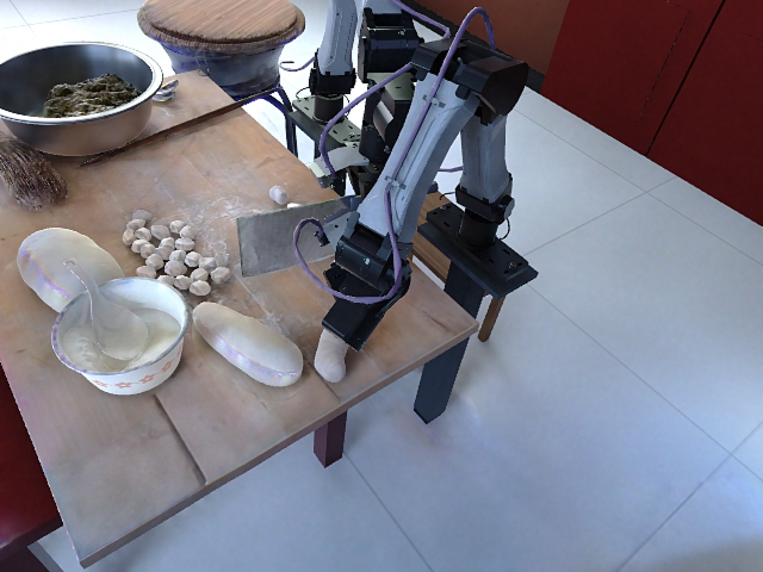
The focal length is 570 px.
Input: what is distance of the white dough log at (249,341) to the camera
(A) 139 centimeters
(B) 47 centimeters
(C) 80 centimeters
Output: (C) 80 centimeters
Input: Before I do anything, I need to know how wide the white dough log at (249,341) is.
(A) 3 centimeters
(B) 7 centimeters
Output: (B) 7 centimeters
